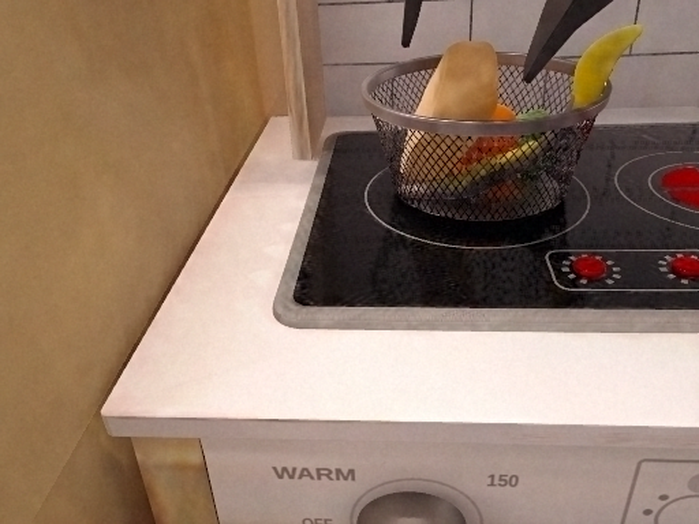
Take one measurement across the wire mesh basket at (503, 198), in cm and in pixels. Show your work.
Physical span ~ 8.6 cm
Opposite edges: (379, 138), (586, 138)
Apparent span = 586 - 379 = 207 px
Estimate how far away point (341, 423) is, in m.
0.190
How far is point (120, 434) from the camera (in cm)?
20.0
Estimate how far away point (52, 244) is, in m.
0.174
